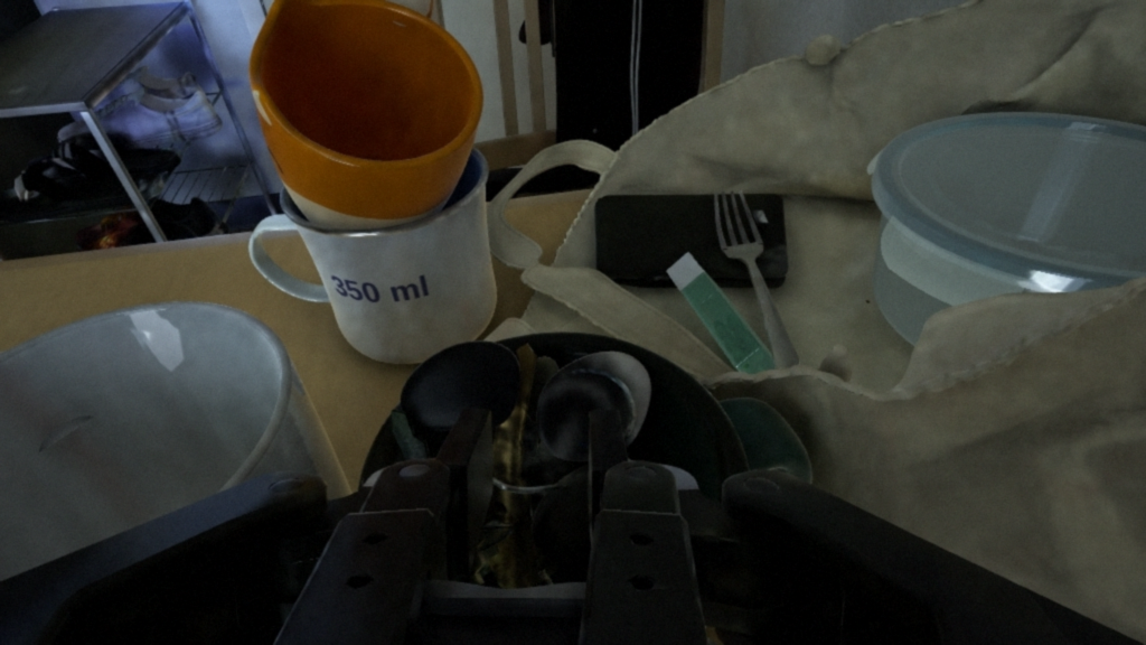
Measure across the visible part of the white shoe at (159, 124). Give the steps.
Real size ~ 11.2 cm
Edge pixels: (155, 95), (162, 145)
Size in the image = sqrt((162 - 155)**2 + (145 - 95)**2) = 50 px
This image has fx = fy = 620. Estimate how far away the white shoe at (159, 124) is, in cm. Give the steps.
Distance = focal length * real size / size in the image = 620 * 11.2 / 50 = 138.9 cm
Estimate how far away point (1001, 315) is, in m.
0.201
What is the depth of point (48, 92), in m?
1.052
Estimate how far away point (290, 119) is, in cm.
27.1
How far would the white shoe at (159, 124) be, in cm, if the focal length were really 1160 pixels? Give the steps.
Distance = focal length * real size / size in the image = 1160 * 11.2 / 50 = 259.8 cm
